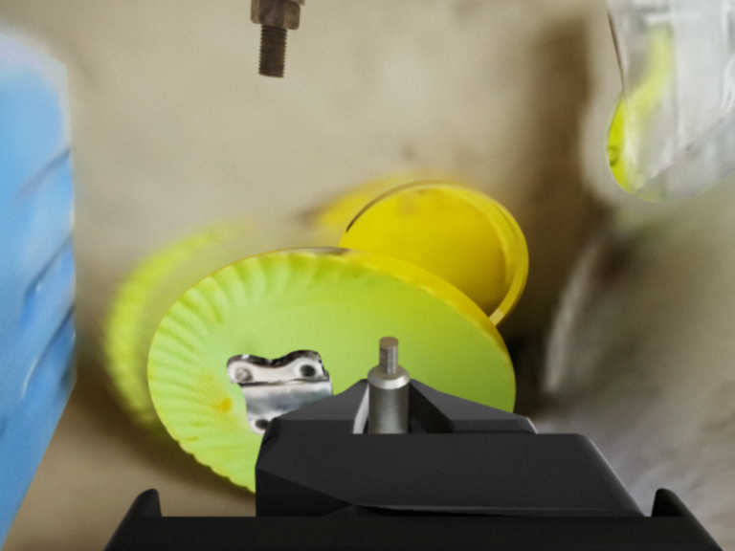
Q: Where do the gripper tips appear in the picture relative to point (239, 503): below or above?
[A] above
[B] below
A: A
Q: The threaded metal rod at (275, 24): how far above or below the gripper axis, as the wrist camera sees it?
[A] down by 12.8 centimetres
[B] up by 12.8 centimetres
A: B
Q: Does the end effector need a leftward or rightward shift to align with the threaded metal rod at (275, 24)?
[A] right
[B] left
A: B
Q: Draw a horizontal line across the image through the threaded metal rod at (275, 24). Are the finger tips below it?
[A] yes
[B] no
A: A
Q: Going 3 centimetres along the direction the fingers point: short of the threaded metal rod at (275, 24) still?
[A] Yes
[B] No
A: B
